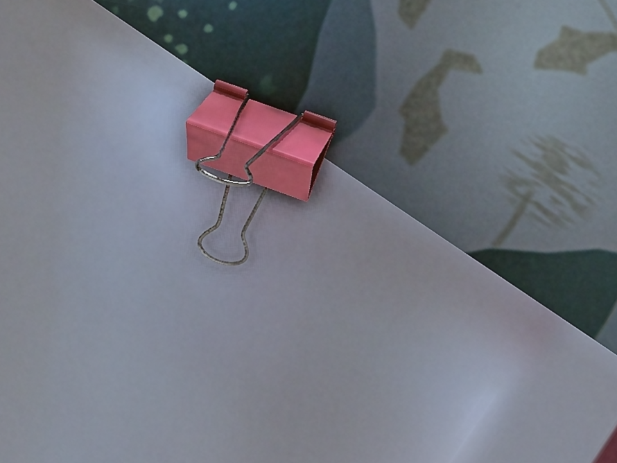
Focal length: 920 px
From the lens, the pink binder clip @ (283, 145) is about 12.9 inches away.
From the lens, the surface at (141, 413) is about 13.4 inches away.
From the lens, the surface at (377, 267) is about 13.4 inches away.
